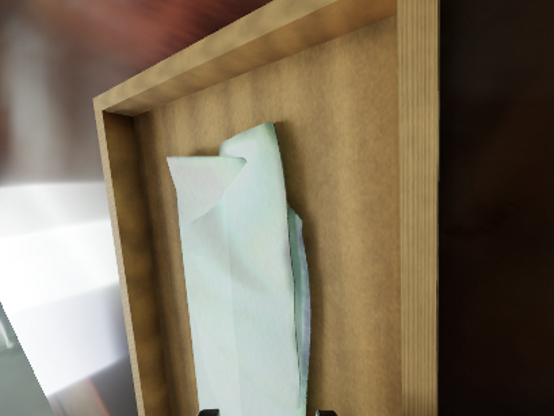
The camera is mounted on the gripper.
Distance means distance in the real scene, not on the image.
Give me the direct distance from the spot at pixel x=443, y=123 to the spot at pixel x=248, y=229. Approximately 3.0 inches.
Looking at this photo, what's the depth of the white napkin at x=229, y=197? Approximately 4.5 inches.
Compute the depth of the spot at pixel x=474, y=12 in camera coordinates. Approximately 3.0 inches.
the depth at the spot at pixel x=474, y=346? Approximately 3.2 inches.
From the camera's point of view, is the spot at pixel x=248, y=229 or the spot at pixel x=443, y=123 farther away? The spot at pixel x=248, y=229.
